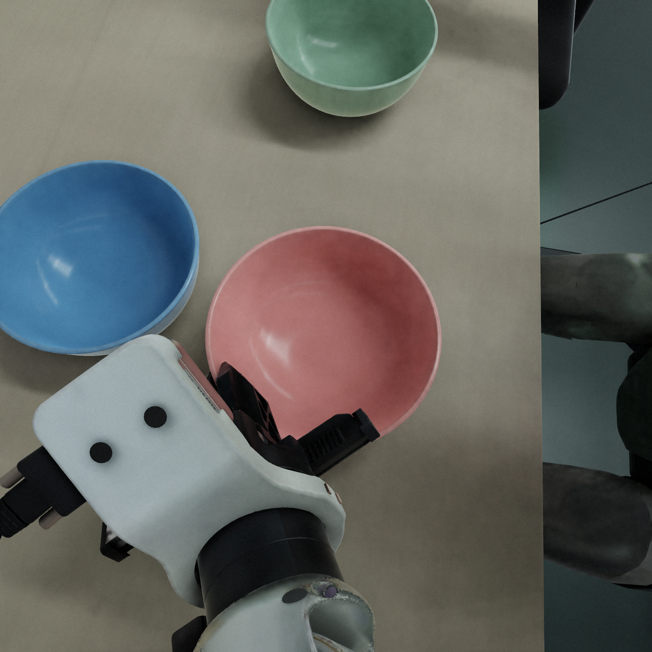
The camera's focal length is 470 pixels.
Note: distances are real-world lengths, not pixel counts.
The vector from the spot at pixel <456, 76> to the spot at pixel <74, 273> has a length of 0.362 meters.
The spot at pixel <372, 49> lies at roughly 0.413 meters from the camera.
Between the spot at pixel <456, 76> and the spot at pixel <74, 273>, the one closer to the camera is the spot at pixel <74, 273>.
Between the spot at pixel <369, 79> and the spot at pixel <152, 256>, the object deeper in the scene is the spot at pixel <369, 79>.
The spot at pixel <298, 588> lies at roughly 0.133 meters from the camera.
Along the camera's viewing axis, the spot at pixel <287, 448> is 0.189 meters out.
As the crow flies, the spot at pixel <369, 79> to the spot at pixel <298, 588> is 0.402 meters.
